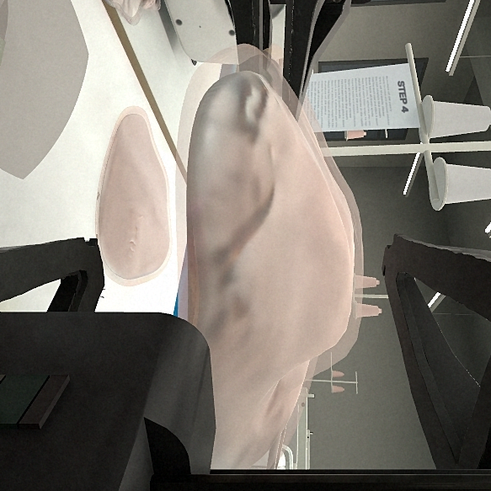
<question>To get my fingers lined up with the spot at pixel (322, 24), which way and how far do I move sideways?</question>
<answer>3.2 cm right</answer>
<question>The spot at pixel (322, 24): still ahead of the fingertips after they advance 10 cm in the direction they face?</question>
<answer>no</answer>
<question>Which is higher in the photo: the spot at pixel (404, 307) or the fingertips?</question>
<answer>the fingertips</answer>
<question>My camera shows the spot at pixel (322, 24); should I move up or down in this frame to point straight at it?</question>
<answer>up</answer>
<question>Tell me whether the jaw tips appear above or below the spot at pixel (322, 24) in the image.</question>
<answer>below</answer>
